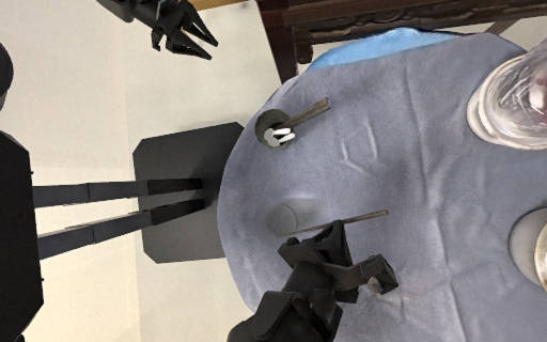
From this vantage point, how far off is the surface at (265, 294) (inches)? Format: JSON
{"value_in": 10.5}
distance camera the chopstick @ (347, 220)
(Unit: inches) Format: JSON
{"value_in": 13.5}
Given 7 inches, is the surface at (4, 67) nearer the camera than that? Format: JSON
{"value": false}
the camera and the surface at (158, 254) less than 30 inches apart? Format: JSON
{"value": false}
